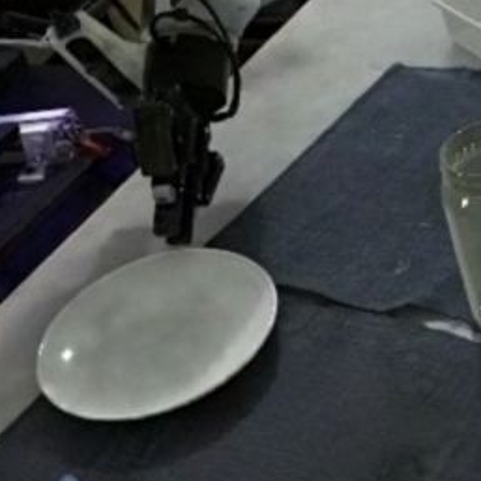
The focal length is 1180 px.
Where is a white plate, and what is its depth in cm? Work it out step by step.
Pixel: (201, 307)
Endpoints: (43, 391), (271, 277)
Apparent span = sqrt((271 - 43)**2 + (391 - 277)**2) = 255 px
Actual span ~ 19.6 cm
Distance from the camera = focal length * actual span / apparent span = 1180 * 19.6 / 255 = 90.7 cm
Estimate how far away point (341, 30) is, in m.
1.295
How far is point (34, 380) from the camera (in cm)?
95.8
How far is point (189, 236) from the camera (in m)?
0.988
